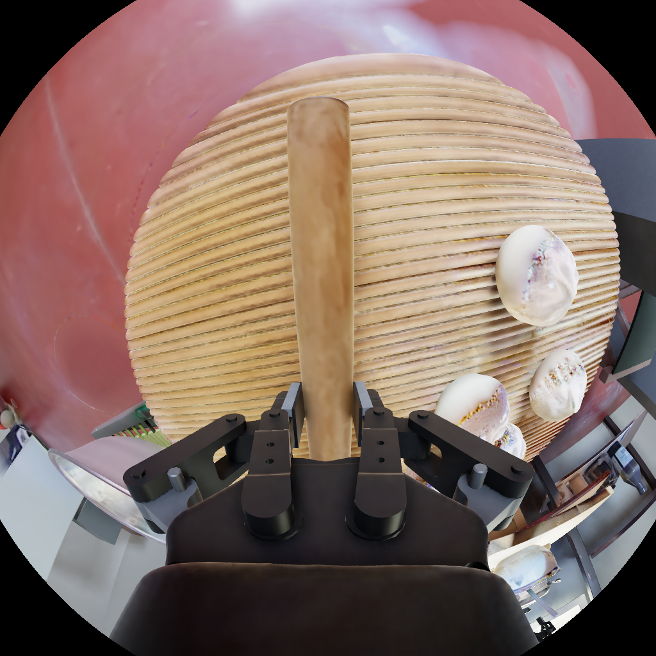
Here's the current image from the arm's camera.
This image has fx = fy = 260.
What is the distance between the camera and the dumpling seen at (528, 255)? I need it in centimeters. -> 11.3
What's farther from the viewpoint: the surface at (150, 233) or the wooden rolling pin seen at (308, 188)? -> surface at (150, 233)
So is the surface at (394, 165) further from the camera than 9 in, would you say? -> no
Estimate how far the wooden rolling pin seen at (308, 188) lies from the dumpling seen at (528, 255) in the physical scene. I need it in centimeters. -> 12.2
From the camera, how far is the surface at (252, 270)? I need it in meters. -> 0.145
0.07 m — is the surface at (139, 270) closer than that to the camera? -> no
